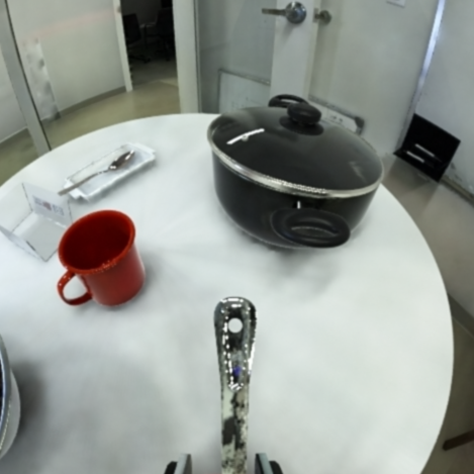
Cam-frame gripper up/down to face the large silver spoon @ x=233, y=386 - Up.
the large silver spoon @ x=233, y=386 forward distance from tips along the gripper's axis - 0.8 in.
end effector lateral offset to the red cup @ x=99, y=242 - Left: 6.2 in.
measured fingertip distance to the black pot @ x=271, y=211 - 10.1 in.
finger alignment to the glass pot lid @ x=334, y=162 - Right: 5.0 in, up: 10.3 in.
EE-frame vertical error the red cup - Up: 7.1 in.
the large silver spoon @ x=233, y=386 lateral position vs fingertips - Right: 0.3 in.
